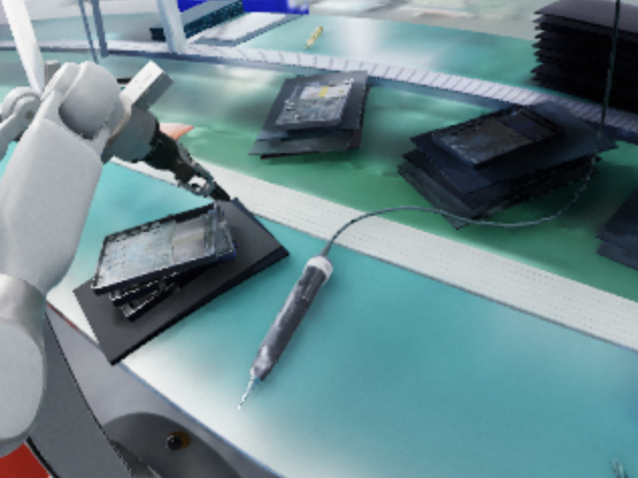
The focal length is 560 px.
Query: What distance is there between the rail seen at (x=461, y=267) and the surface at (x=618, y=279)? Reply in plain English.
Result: From the rail seen at (x=461, y=267) to the surface at (x=618, y=279) it is 0.241 m.
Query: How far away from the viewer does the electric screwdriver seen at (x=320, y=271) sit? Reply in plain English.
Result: In this image, the depth of the electric screwdriver seen at (x=320, y=271) is roughly 0.805 m.
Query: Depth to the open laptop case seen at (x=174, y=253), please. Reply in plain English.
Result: The open laptop case seen at (x=174, y=253) has a depth from the camera of 0.872 m.
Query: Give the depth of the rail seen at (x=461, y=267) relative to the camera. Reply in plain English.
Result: The camera is separated from the rail seen at (x=461, y=267) by 0.794 m.
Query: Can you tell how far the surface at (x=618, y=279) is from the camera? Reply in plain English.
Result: Looking through the camera, the surface at (x=618, y=279) is about 0.747 m away.
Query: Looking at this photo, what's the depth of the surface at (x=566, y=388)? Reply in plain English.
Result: The range from the camera to the surface at (x=566, y=388) is 0.602 m.
